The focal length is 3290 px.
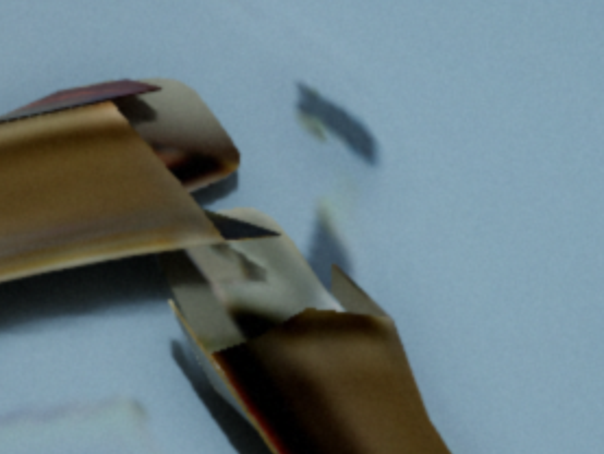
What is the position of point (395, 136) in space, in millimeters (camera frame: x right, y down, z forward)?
(13, -13, 456)

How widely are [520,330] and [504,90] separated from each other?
4.4 centimetres

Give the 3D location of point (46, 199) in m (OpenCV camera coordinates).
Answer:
(-0.031, -0.003, 0.401)

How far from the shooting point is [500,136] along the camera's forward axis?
18.42 inches

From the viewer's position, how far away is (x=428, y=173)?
45.5cm

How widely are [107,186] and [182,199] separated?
0.010 m

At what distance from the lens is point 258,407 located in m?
0.399

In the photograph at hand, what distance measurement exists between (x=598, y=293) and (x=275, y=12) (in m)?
0.060

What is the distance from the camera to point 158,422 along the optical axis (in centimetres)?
40.1

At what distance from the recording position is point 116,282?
411mm

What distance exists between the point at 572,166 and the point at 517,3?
0.030m

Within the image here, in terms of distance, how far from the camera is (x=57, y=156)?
0.407 m

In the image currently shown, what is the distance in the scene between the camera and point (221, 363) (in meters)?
0.400

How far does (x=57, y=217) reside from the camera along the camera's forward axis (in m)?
0.400

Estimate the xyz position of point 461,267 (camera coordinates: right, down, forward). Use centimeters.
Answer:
(2.2, 0.5, 44.7)

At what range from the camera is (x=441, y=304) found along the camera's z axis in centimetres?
44.1
